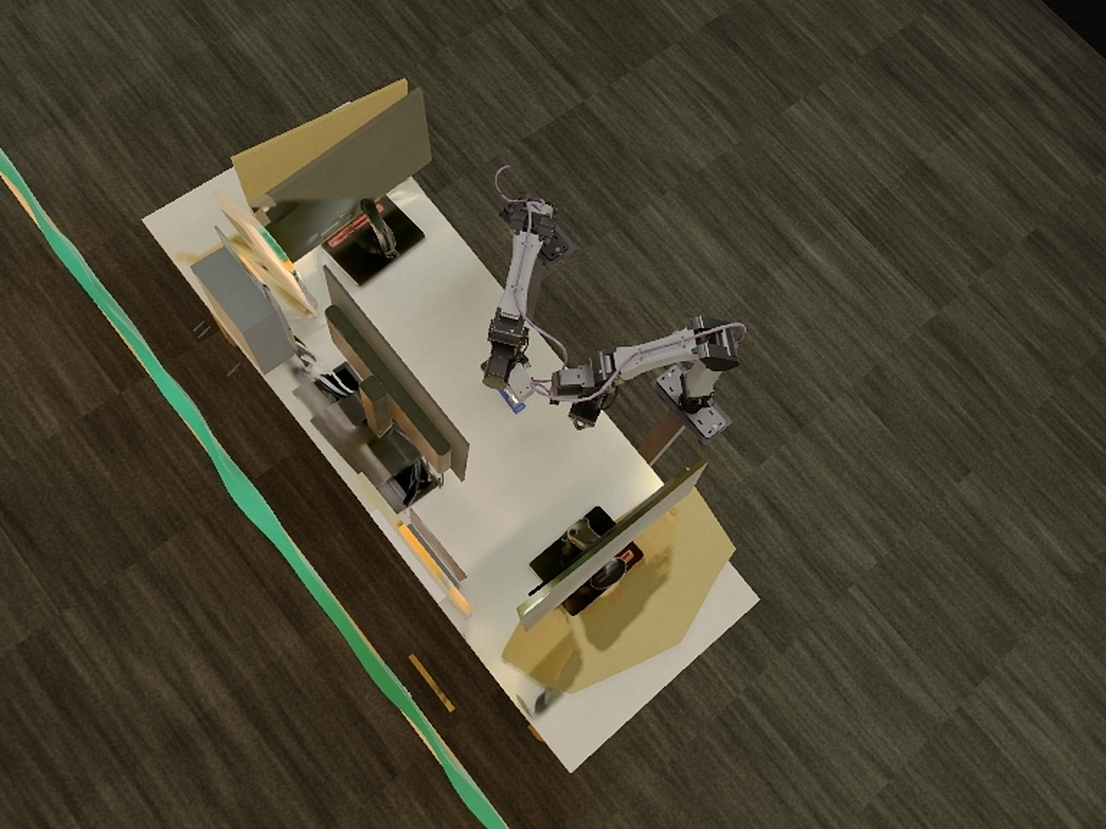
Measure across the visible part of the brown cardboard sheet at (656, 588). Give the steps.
Physical size ≈ 57.8 cm
Endpoints: (537, 681), (725, 535)
Size in the image = sqrt((725 - 537)^2 + (681 - 535)^2) = 238 px
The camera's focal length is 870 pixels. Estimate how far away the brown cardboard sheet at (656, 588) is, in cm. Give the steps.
Distance from the camera = focal length * physical size / size in the image = 870 * 57.8 / 238 = 211.3 cm
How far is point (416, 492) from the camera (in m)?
2.091
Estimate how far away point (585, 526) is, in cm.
200.3
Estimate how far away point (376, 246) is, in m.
2.273
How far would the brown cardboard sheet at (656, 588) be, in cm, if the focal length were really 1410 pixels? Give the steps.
Distance from the camera = focal length * physical size / size in the image = 1410 * 57.8 / 238 = 342.4 cm
